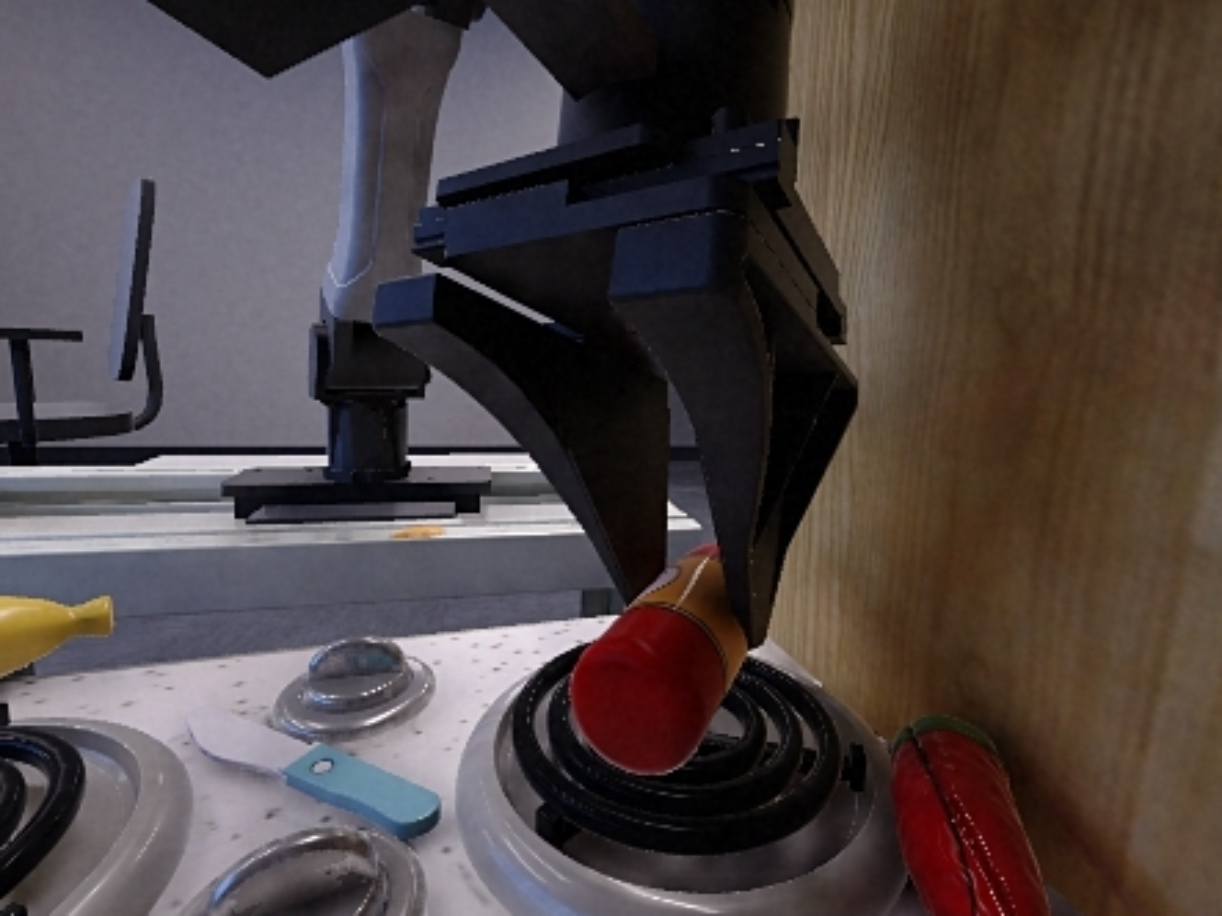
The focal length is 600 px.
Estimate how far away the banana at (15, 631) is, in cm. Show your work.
Real span ≈ 2.7 cm
Edges: (3, 596), (26, 664)
Apparent span = sqrt((26 - 3)^2 + (664 - 596)^2) = 72 px
Depth = focal length * real span / apparent span = 600 * 2.7 / 72 = 22.5 cm
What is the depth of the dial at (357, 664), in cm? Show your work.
Real span ≈ 2.6 cm
Edges: (357, 634), (357, 711)
Apparent span = 711 - 634 = 77 px
Depth = focal length * real span / apparent span = 600 * 2.6 / 77 = 20.3 cm
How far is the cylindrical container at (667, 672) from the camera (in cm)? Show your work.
Real span ≈ 4.7 cm
Edges: (593, 747), (730, 610)
Apparent span = sqrt((730 - 593)^2 + (747 - 610)^2) = 194 px
Depth = focal length * real span / apparent span = 600 * 4.7 / 194 = 14.5 cm
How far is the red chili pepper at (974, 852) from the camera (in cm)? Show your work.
Real span ≈ 2.7 cm
Edges: (909, 874), (1025, 835)
Apparent span = sqrt((1025 - 909)^2 + (874 - 835)^2) = 122 px
Depth = focal length * real span / apparent span = 600 * 2.7 / 122 = 13.3 cm
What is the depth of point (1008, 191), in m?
0.17
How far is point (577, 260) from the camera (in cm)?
10.9
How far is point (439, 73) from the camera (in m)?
0.37
